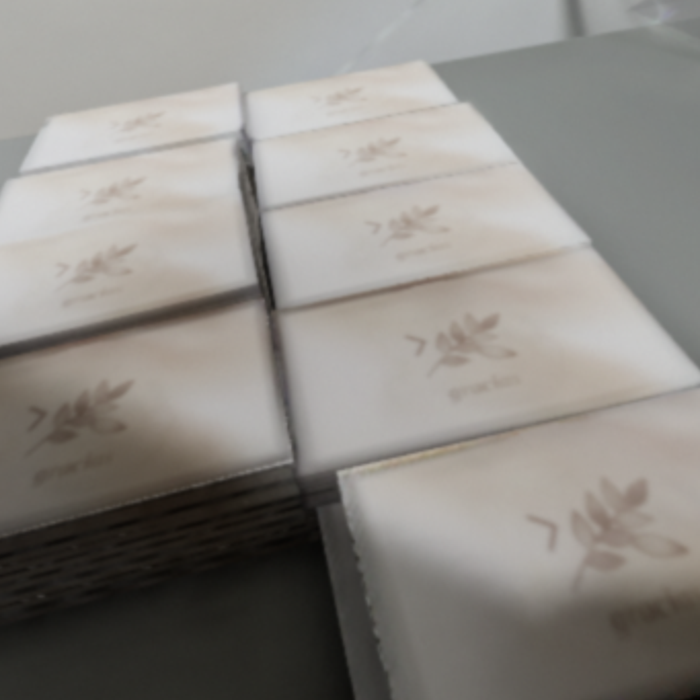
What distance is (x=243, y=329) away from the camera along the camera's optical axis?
127 mm

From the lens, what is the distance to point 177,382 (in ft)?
0.386

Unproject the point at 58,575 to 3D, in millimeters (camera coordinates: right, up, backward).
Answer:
(-63, -49, -109)

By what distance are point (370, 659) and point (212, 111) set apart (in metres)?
0.215

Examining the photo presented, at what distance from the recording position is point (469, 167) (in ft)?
0.570

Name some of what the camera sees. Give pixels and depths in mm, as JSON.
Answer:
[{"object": "card", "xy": [189, 419], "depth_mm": 110}]

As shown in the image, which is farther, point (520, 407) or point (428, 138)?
point (428, 138)

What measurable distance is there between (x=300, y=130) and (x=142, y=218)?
0.079 meters

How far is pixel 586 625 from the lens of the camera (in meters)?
0.080

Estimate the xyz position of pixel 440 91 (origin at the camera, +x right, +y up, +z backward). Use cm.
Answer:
(3.9, 11.0, -21.8)

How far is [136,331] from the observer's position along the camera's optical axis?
0.430ft

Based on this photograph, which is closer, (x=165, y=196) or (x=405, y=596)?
(x=405, y=596)

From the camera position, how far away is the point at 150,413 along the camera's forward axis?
112 millimetres

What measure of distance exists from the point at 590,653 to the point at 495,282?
87 mm

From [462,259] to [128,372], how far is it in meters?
0.093

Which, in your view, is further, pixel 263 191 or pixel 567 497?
pixel 263 191

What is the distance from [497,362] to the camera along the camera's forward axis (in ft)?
0.380

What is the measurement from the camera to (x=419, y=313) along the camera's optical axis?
0.129 metres
